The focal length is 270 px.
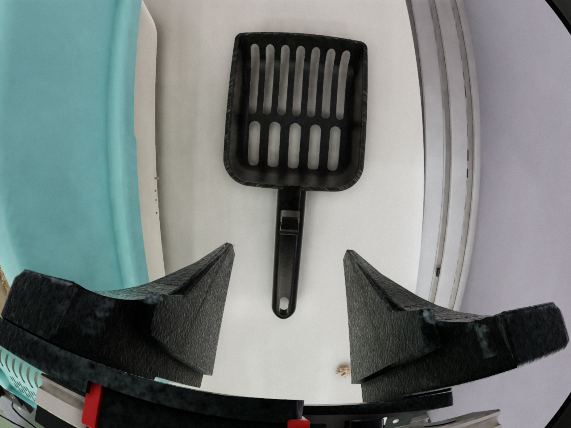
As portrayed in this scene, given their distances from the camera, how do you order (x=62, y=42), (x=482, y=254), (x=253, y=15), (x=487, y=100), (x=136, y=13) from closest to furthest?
(x=62, y=42) → (x=136, y=13) → (x=253, y=15) → (x=487, y=100) → (x=482, y=254)

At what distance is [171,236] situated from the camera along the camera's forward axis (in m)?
0.230

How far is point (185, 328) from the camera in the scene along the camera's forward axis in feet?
0.268

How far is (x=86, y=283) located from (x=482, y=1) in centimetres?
41.6

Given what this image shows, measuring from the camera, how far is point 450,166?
0.227 meters

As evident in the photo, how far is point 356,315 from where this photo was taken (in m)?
0.115

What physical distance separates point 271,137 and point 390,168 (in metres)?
0.102

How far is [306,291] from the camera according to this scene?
239 millimetres

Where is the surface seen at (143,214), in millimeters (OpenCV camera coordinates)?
(-102, 0, 176)

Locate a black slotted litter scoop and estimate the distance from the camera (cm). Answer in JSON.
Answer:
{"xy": [239, 93], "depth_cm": 19.1}

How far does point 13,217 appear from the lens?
71 millimetres

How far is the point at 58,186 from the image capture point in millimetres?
94

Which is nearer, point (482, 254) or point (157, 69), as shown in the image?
point (157, 69)

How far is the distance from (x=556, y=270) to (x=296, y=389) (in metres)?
0.287

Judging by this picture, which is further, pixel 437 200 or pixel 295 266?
pixel 437 200

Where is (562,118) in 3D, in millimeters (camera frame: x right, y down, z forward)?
(215, -74, 123)

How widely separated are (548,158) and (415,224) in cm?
13.9

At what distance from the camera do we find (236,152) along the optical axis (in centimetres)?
20.5
